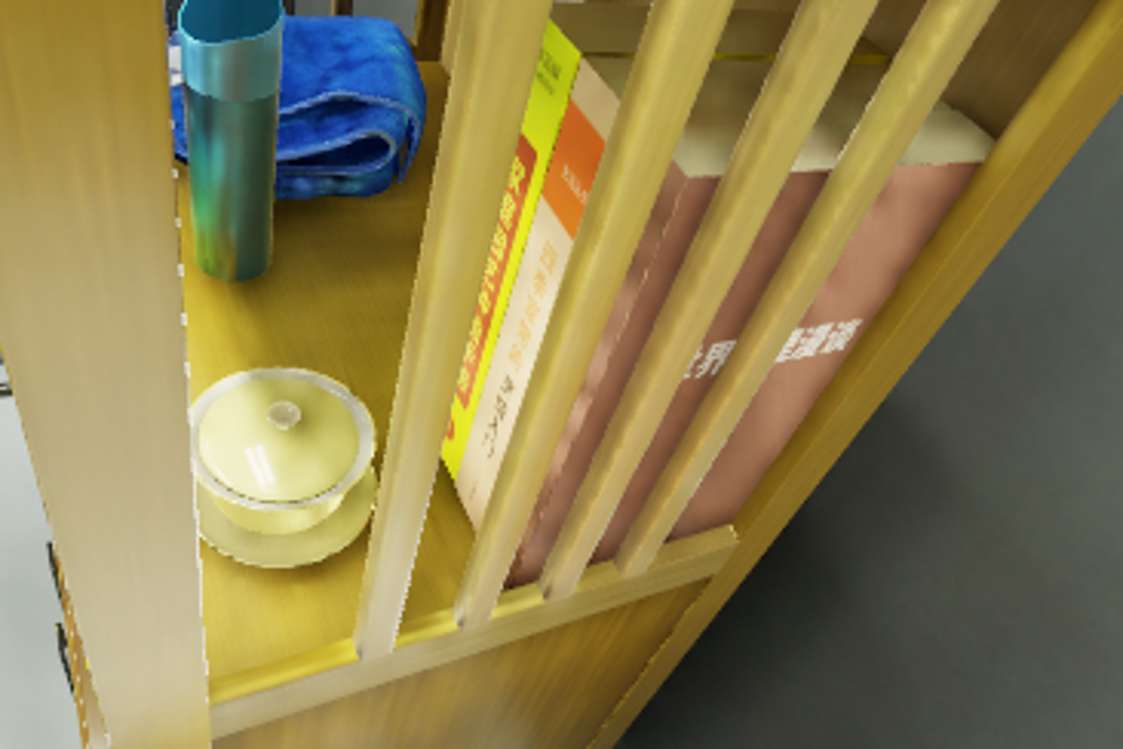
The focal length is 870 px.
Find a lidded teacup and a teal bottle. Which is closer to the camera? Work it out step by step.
Lidded teacup: at (268, 517), depth ≈ 44.6 cm
Teal bottle: at (228, 173), depth ≈ 55.9 cm
Compare the depths: 44.6 < 55.9
Closer to the camera: lidded teacup
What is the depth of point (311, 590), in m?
0.48
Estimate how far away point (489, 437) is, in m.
0.49
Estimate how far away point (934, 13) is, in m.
0.28
